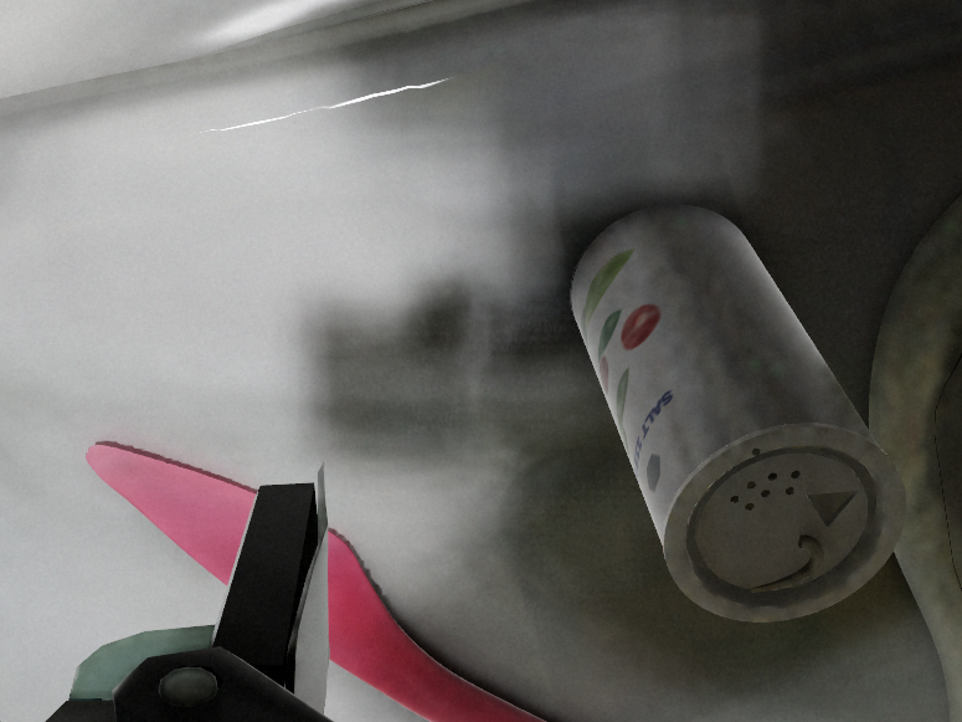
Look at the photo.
1. tcp to the white shaker container near 732,338 along the approach axis, how far
(a) 40 mm (b) 25 mm (c) 103 mm (d) 64 mm
(c)
2. The surface at 483,681 — depth?
(a) 390 mm (b) 776 mm
(a)
3. Robot, how far forward along the tool axis is the surface at 345,191 from your fingertips?
(a) 152 mm (b) 323 mm
(a)
4. Let me know the depth of the surface at 121,343.
(a) 1477 mm (b) 702 mm (c) 334 mm (d) 159 mm
(c)
5. So is the white shaker container near 732,338 left of the fingers, or right of them?
(a) left (b) right
(b)
6. The gripper must shift which way to line up with the surface at 121,343, left or right?
(a) left (b) right
(a)
